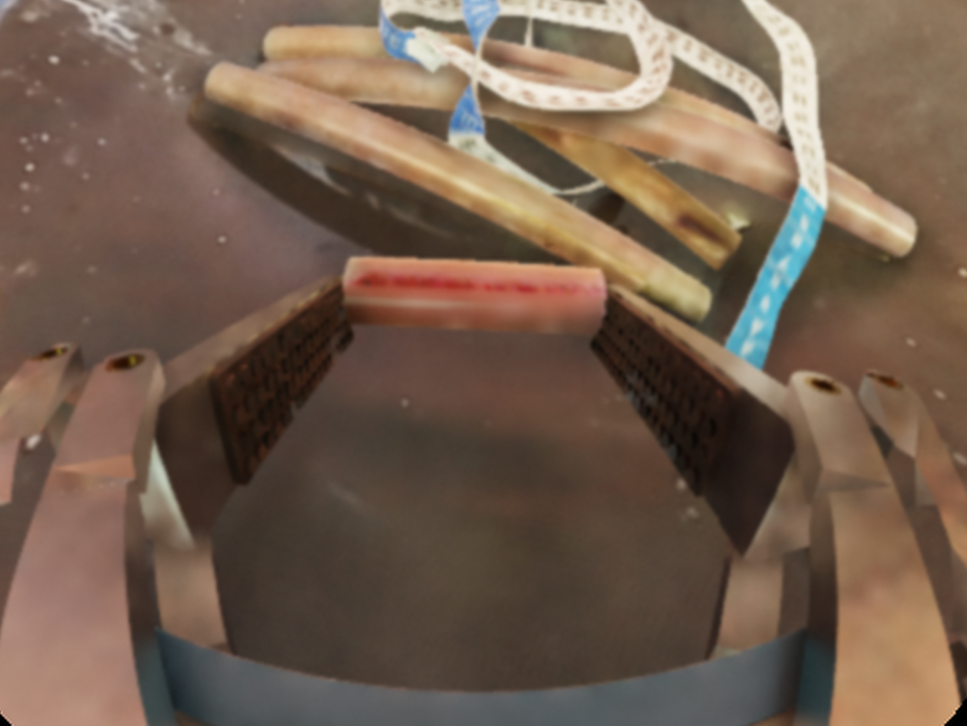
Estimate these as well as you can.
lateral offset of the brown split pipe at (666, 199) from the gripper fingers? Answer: Right 84 mm
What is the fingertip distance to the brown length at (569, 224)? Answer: About 50 mm
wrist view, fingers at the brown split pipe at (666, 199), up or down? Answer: Up
